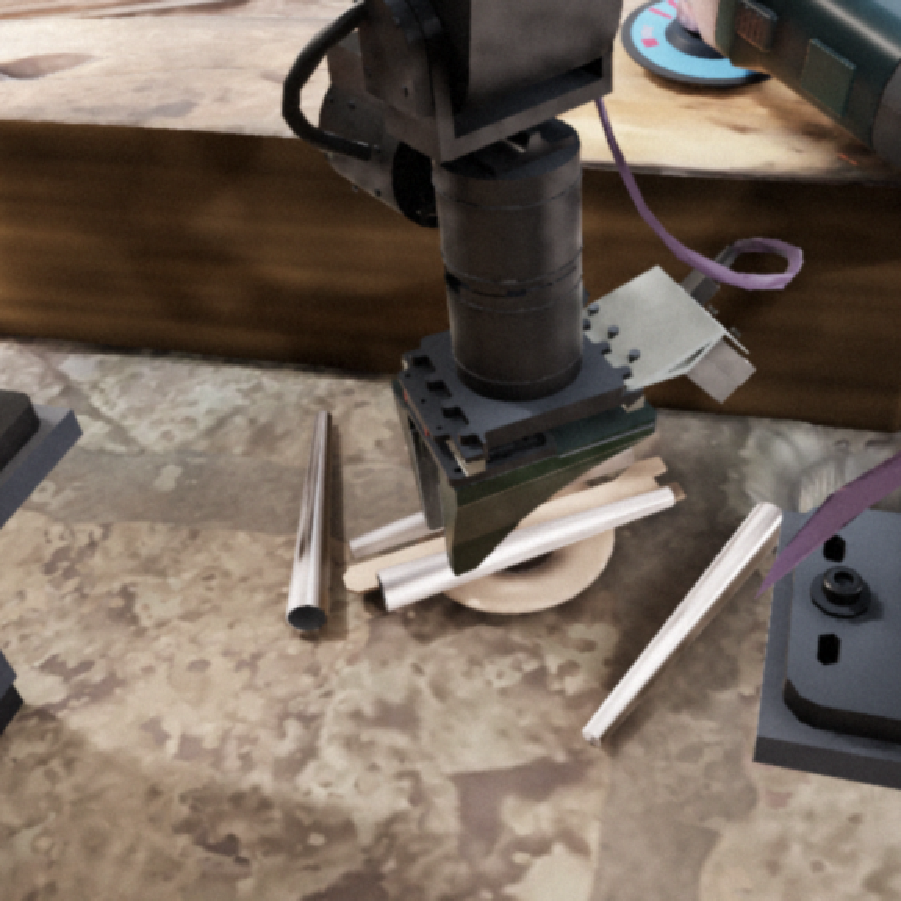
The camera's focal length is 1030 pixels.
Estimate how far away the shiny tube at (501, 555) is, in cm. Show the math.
True span ≈ 15.9 cm
Opposite edges: (380, 591), (673, 504)
Span in the image = √((673 − 380)² + (591 − 504)²) = 306 px
Distance from the camera = focal length × true span / span in the image = 1030 × 15.9 / 306 = 53.5 cm
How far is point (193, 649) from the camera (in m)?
0.513
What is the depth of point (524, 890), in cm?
41.4
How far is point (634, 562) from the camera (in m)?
0.534
